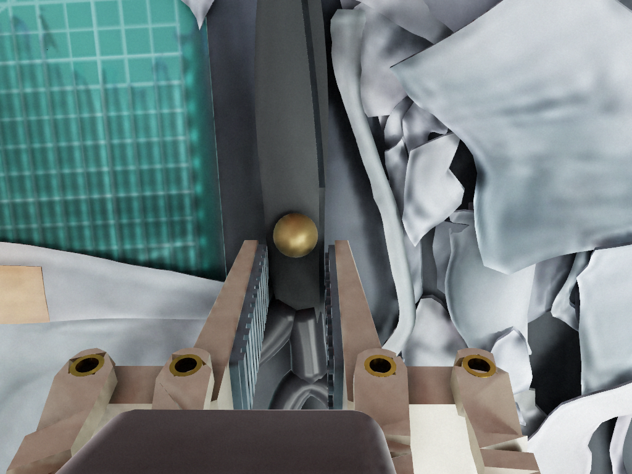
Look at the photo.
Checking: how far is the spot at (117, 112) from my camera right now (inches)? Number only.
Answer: 6.8
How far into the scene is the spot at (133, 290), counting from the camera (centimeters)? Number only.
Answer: 18.0
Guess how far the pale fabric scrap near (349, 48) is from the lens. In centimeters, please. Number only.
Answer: 16.0
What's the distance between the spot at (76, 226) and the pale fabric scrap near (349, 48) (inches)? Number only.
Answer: 4.8
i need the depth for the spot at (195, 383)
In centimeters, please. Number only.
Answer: 8.2
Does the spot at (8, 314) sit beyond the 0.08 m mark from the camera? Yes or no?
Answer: yes
